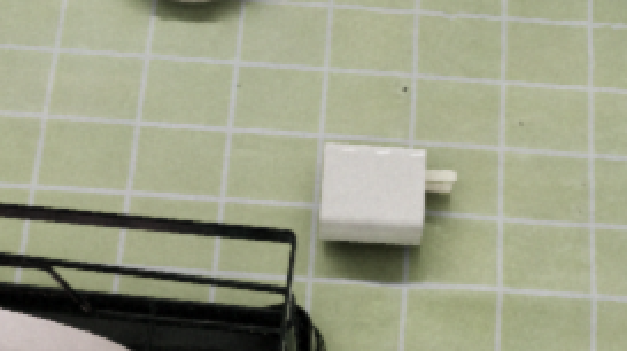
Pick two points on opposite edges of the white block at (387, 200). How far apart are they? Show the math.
Real span: about 4.8 cm
Edges: (384, 243), (391, 147)
Span in the image = sqrt((391 - 384)^2 + (243 - 147)^2) = 96 px
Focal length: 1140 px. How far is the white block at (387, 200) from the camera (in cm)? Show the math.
Distance = focal length * real span / span in the image = 1140 * 4.8 / 96 = 57.0 cm
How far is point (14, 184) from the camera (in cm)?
57.7
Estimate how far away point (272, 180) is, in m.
0.59
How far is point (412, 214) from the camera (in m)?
0.55
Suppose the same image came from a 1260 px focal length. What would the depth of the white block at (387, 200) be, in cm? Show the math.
Distance = focal length * real span / span in the image = 1260 * 4.8 / 96 = 63.0 cm
